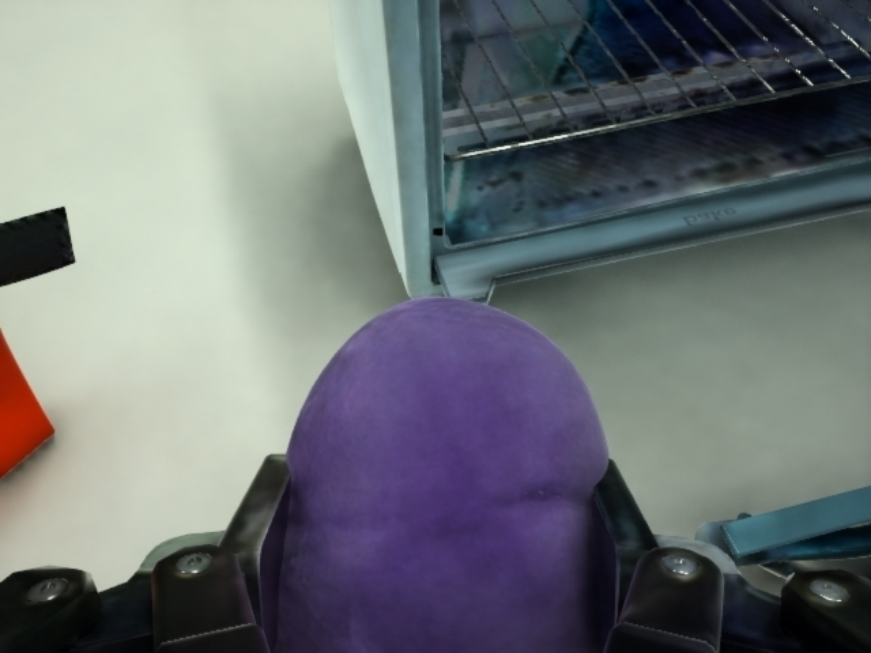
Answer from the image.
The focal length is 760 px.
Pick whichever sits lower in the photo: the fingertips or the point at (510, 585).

the point at (510, 585)

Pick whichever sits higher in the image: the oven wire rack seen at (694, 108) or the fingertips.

the oven wire rack seen at (694, 108)

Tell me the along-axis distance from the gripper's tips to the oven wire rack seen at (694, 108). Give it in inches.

7.2 in

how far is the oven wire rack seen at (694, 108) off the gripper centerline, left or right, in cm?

right: 10.6 cm

